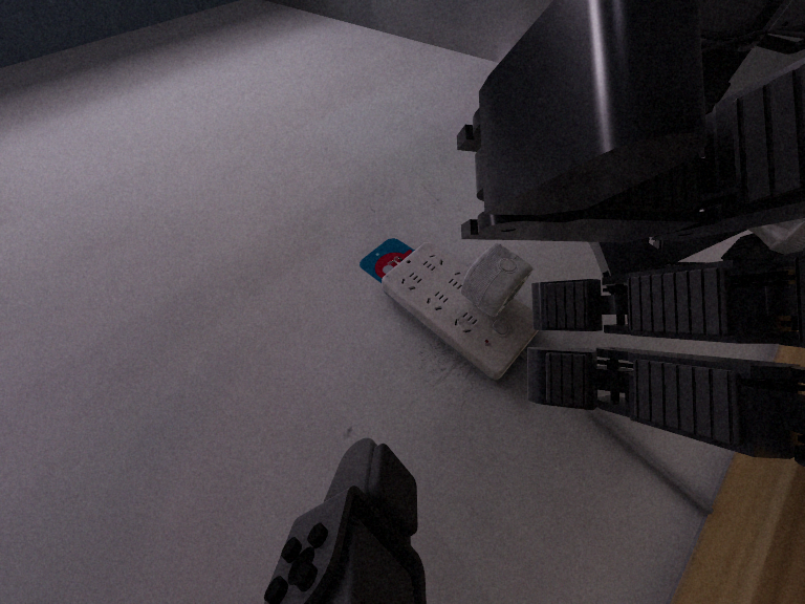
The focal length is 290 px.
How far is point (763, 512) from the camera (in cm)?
20.1
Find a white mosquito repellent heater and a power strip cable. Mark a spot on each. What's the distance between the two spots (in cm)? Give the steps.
White mosquito repellent heater: at (506, 279), depth: about 26.1 cm
Power strip cable: at (697, 500), depth: about 23.9 cm
Offset in the image plane: about 23.7 cm
Depth offset = 26.1 - 23.9 = 2.2 cm
Straight-line distance = sqrt(offset in the image plane^2 + depth offset^2) = sqrt(23.7^2 + 2.2^2) = 23.8 cm
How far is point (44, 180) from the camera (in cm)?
61.4
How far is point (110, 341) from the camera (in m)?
0.384
